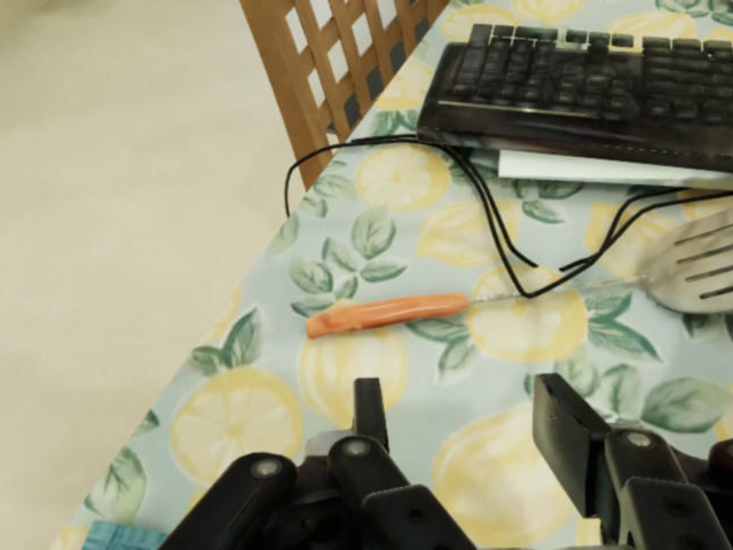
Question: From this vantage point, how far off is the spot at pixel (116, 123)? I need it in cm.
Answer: It's 176.3 centimetres away.

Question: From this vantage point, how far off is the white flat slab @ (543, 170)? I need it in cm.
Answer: It's 42.6 centimetres away.

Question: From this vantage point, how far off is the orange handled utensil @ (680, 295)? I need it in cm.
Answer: It's 36.8 centimetres away.

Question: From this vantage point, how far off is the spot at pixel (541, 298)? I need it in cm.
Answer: It's 38.3 centimetres away.

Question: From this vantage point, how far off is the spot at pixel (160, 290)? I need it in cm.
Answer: It's 136.0 centimetres away.

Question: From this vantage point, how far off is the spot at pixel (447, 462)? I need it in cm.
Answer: It's 32.2 centimetres away.

